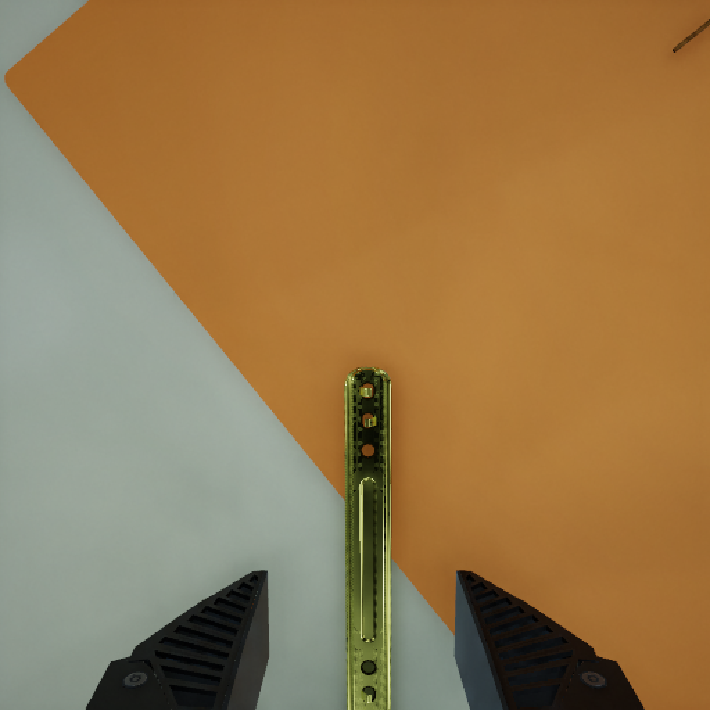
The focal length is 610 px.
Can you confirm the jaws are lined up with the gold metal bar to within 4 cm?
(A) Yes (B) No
(A) Yes
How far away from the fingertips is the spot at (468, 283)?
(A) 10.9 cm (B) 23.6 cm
(A) 10.9 cm
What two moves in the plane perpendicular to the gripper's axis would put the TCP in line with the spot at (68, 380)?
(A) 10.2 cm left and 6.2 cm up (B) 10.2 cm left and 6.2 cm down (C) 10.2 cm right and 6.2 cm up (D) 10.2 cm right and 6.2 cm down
(A) 10.2 cm left and 6.2 cm up
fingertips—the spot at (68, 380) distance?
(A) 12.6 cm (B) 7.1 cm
(A) 12.6 cm
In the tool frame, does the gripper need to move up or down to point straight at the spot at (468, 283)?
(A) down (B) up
(B) up
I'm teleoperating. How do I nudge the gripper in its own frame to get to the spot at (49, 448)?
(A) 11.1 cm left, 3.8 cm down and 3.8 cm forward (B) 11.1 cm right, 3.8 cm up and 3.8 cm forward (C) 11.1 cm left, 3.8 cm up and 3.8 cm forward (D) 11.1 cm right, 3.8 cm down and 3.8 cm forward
(C) 11.1 cm left, 3.8 cm up and 3.8 cm forward
